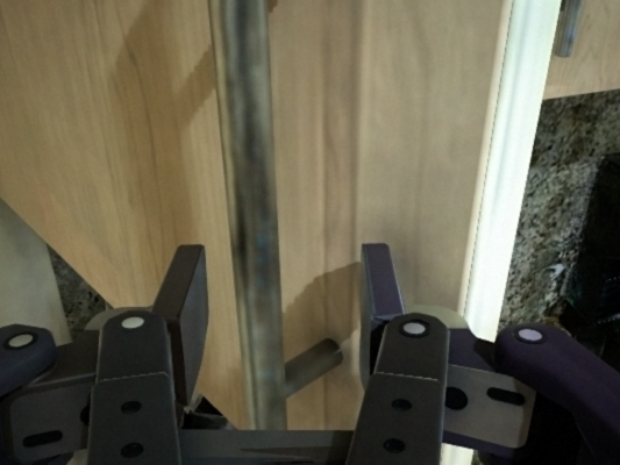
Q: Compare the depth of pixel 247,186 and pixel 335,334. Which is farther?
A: pixel 335,334
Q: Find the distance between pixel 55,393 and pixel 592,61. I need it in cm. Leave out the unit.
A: 58
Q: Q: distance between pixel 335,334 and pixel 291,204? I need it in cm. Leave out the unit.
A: 4
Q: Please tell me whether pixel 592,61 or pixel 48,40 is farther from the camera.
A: pixel 592,61
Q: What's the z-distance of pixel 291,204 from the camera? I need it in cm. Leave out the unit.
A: 20
